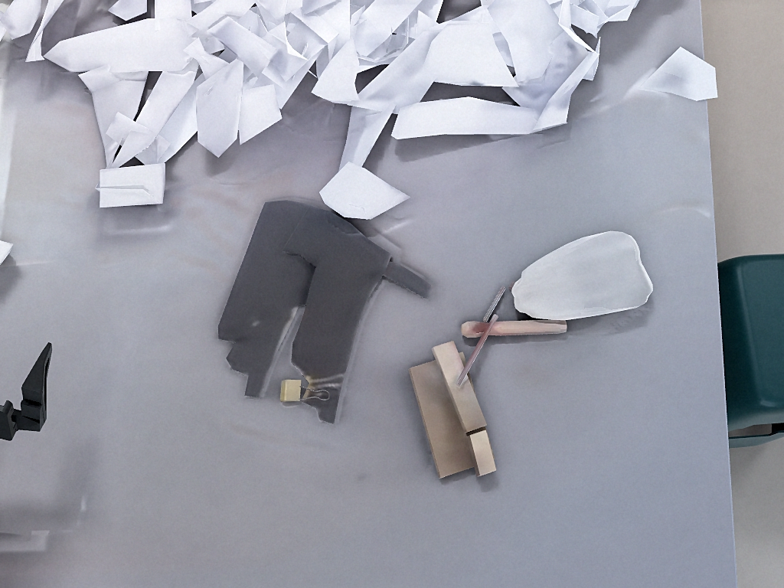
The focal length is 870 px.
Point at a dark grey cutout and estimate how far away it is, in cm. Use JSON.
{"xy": [269, 305], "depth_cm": 112.5}
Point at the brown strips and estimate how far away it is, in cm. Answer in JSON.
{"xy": [445, 458], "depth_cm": 110.2}
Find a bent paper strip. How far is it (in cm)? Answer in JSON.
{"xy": [145, 190], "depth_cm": 108.9}
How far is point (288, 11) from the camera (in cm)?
109.4
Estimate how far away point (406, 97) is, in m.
1.204
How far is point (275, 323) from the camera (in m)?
1.120
